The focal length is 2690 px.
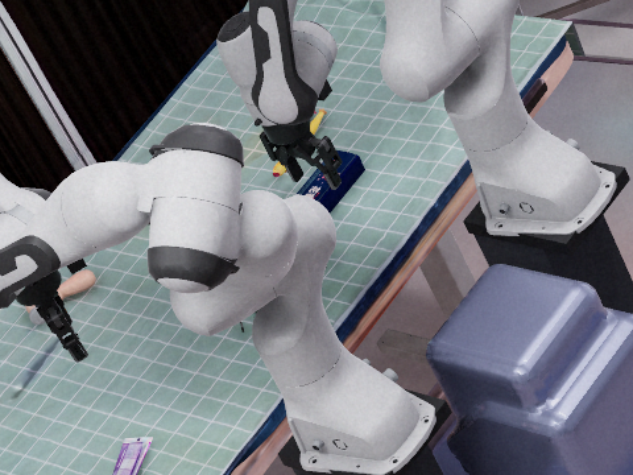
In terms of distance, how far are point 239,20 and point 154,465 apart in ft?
2.291

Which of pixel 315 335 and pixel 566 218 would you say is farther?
pixel 566 218

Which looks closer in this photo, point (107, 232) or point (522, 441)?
point (107, 232)

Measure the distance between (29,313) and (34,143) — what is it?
1.584 ft

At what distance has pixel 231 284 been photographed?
3.627 meters

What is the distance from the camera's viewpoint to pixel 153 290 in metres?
4.389

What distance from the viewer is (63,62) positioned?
483.7cm

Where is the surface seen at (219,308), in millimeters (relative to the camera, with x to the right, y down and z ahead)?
(-133, 97, 3681)

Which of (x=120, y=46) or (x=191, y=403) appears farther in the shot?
(x=120, y=46)

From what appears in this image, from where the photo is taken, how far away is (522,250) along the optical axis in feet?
13.650

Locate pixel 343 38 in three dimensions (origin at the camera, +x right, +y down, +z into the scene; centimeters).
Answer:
(4.7, -34.8, 471.3)

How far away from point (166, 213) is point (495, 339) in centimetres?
72.7

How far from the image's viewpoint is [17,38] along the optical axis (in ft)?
15.592

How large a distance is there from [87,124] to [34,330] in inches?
23.41

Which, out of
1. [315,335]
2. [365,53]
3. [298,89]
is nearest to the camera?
[315,335]

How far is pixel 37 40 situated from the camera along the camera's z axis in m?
4.789

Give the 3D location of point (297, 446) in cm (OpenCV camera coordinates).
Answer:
(-2.8, 30.7, 394.5)

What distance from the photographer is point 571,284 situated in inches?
155.96

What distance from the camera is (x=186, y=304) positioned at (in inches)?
145.47

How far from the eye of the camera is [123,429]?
13.678 ft

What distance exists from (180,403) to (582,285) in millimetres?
663

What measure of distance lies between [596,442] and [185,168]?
34.26 inches

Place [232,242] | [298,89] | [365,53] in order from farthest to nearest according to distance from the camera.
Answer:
1. [365,53]
2. [298,89]
3. [232,242]
